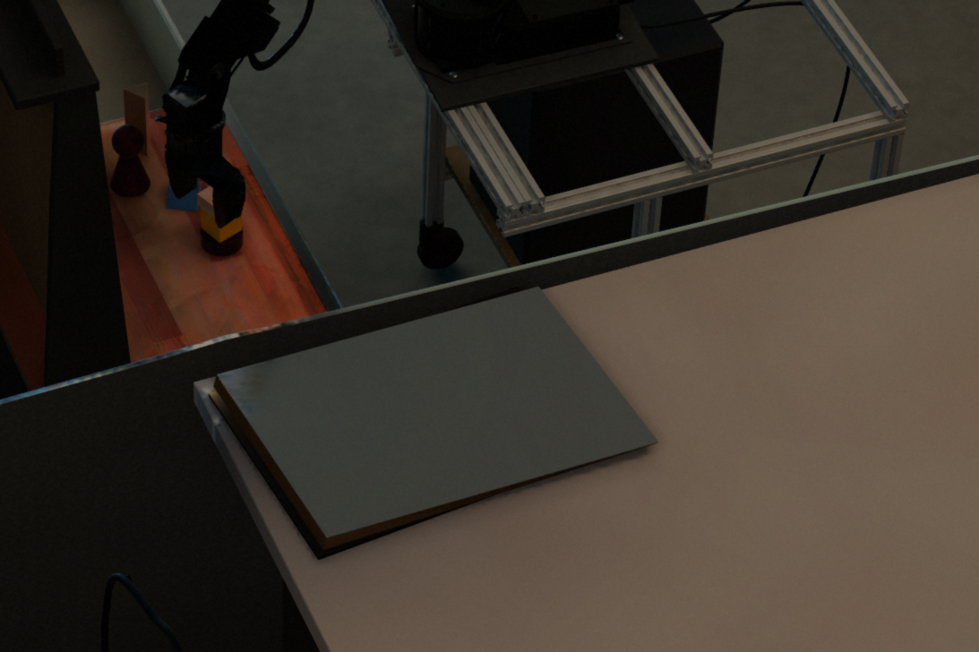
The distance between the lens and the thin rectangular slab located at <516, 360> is 3.15 metres.
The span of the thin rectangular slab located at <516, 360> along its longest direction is 0.31 metres.
